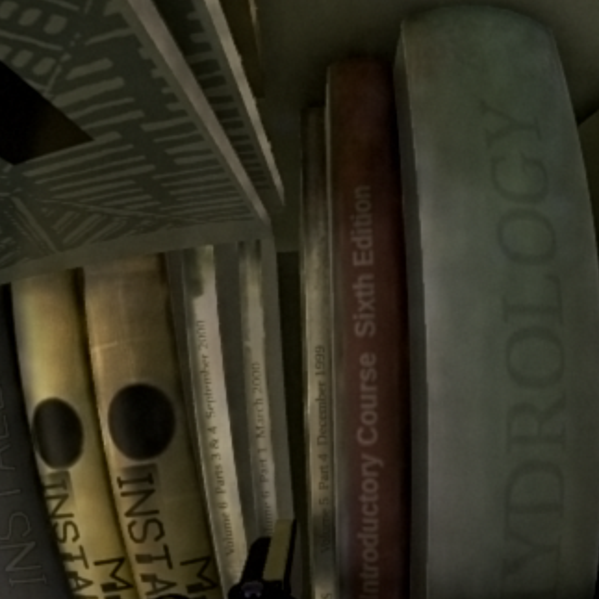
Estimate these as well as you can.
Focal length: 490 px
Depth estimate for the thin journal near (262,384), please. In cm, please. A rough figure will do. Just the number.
15
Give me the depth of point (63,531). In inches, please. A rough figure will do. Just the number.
6
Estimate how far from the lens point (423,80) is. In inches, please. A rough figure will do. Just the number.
4
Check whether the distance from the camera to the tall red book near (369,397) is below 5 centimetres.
no
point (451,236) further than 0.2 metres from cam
no
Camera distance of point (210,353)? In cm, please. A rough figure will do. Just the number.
15
